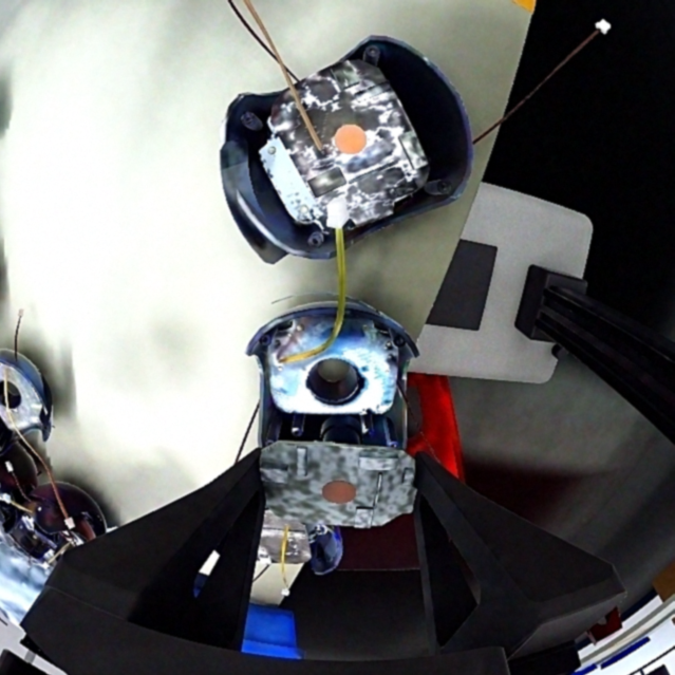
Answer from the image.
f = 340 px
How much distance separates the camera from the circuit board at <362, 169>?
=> roughly 10.8cm
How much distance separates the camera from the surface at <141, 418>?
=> roughly 19.4cm
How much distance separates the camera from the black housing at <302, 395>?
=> roughly 16.2cm
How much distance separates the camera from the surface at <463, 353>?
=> roughly 78.0cm
